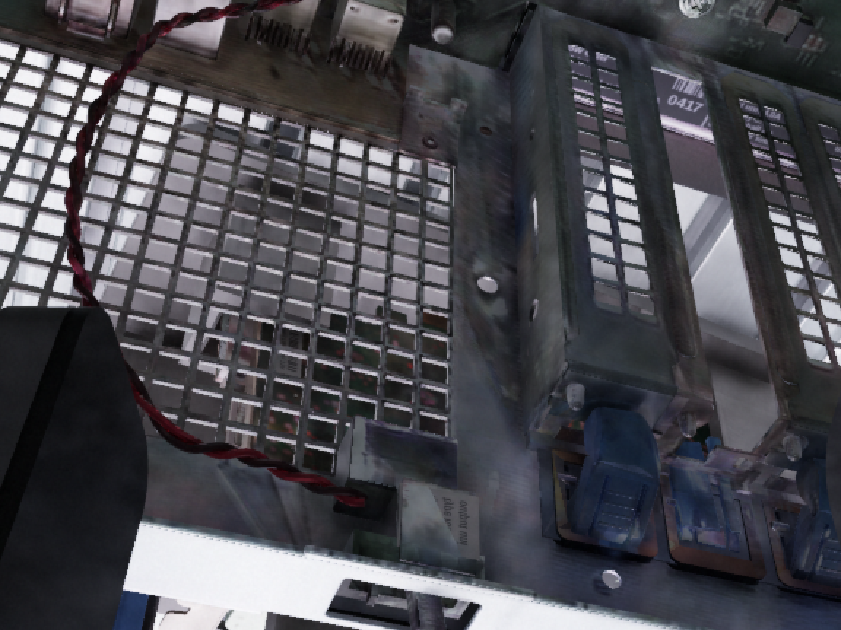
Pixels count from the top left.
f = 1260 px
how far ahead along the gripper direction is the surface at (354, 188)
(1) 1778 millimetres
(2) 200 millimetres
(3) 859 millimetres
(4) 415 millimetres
2
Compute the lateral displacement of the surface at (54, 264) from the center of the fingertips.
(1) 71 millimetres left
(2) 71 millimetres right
1
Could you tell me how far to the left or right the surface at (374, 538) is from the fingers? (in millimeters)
16 millimetres left
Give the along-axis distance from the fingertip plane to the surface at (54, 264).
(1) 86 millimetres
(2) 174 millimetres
1
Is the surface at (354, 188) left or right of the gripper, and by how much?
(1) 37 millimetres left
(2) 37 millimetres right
1
